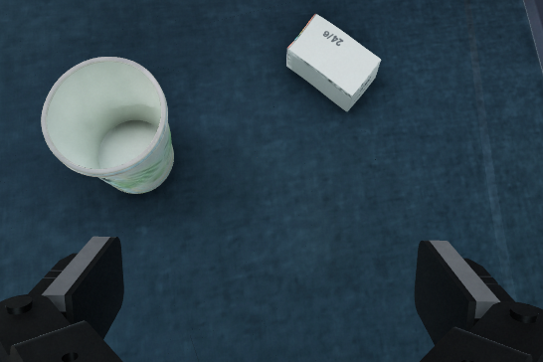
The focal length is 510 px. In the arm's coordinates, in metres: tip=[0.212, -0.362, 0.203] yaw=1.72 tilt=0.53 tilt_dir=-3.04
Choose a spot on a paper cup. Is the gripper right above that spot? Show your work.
Paper cup: pixel (149, 170)
Going straight down, the gripper lands at: (259, 289)
Offset right in the image ~ -0.070 m
Offset up in the image ~ 0.068 m
Image right, in the arm's axes = (cos(yaw), sin(yaw)) = (cos(1.72), sin(1.72)) = (-0.149, 0.989)
Image up, in the arm's axes = (-sin(yaw), cos(yaw)) = (-0.989, -0.149)
Move = offset right * image right + offset up * image up = -0.070 * (-0.149, 0.989) + 0.068 * (-0.989, -0.149) = (-0.057, -0.079) m
New position = tip + move = (0.212, -0.362) + (-0.057, -0.079) = (0.155, -0.441) m
Distance to move = sqrt((-0.057)**2 + (-0.079)**2) = 0.097 m
Lined up (within 0.02 m)? 0.097 >= 0.02, so no
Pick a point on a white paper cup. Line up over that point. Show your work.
White paper cup: pixel (117, 106)
Going straight down, the gripper lands at: (259, 289)
Offset right in the image ~ -0.100 m
Offset up in the image ~ 0.118 m
Image right, in the arm's axes = (cos(yaw), sin(yaw)) = (cos(1.72), sin(1.72)) = (-0.149, 0.989)
Image up, in the arm's axes = (-sin(yaw), cos(yaw)) = (-0.989, -0.149)
Move = offset right * image right + offset up * image up = -0.100 * (-0.149, 0.989) + 0.118 * (-0.989, -0.149) = (-0.102, -0.116) m
New position = tip + move = (0.212, -0.362) + (-0.102, -0.116) = (0.110, -0.478) m
Distance to move = sqrt((-0.102)**2 + (-0.116)**2) = 0.154 m
Lined up already (within 0.02 m)? 0.154 >= 0.02, so no
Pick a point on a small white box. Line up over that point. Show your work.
Small white box: pixel (314, 49)
Going straight down, the gripper lands at: (259, 289)
Offset right in the image ~ 0.036 m
Offset up in the image ~ 0.165 m
Image right, in the arm's axes = (cos(yaw), sin(yaw)) = (cos(1.72), sin(1.72)) = (-0.149, 0.989)
Image up, in the arm's axes = (-sin(yaw), cos(yaw)) = (-0.989, -0.149)
Move = offset right * image right + offset up * image up = 0.036 * (-0.149, 0.989) + 0.165 * (-0.989, -0.149) = (-0.169, 0.011) m
New position = tip + move = (0.212, -0.362) + (-0.169, 0.011) = (0.043, -0.351) m
Distance to move = sqrt((-0.169)**2 + 0.011**2) = 0.169 m
Lined up already (within 0.02 m)? 0.169 >= 0.02, so no
